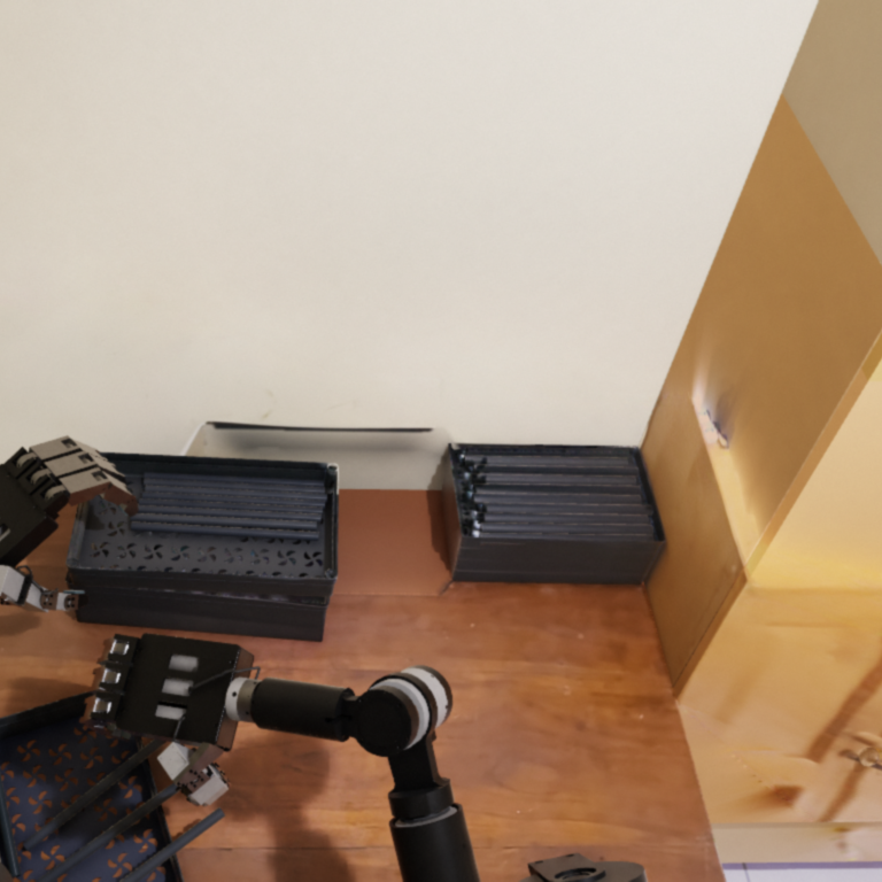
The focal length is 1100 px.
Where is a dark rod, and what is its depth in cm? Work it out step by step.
Location: (284, 535)
Opposite edges: (131, 526), (317, 536)
Apparent span = √((317 − 131)² + (536 − 526)²) = 186 px
True span ≈ 25.5 cm
Depth = focal length × true span ÷ apparent span = 1100 × 25.5 ÷ 186 = 150.8 cm
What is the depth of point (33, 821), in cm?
132.7
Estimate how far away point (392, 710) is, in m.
1.007
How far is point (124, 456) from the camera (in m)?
1.537
